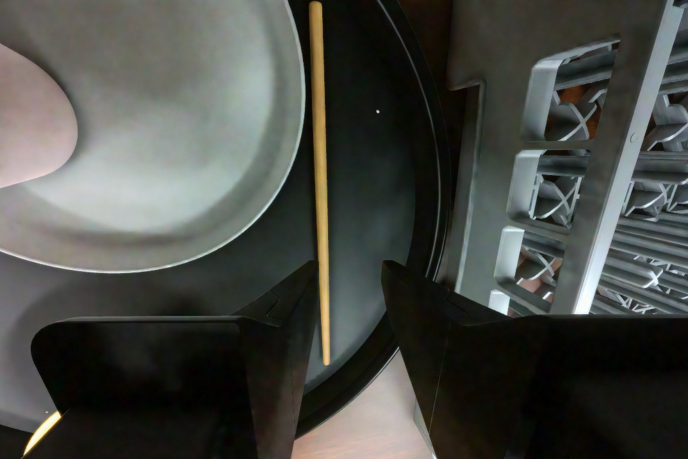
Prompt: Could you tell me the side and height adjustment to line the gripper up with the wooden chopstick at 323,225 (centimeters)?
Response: left by 1.3 centimetres; up by 0.0 centimetres

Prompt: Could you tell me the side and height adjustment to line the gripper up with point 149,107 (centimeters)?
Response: left by 10.2 centimetres; up by 6.9 centimetres

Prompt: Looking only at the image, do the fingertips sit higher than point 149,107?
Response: no

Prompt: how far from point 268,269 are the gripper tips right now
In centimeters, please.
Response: 8.6 centimetres

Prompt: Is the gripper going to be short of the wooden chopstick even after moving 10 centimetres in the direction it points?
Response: no

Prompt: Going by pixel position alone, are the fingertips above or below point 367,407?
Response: above

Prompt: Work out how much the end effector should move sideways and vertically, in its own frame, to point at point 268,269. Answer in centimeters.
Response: left by 5.1 centimetres; down by 3.1 centimetres

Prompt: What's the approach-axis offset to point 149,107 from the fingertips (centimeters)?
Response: 5.1 centimetres

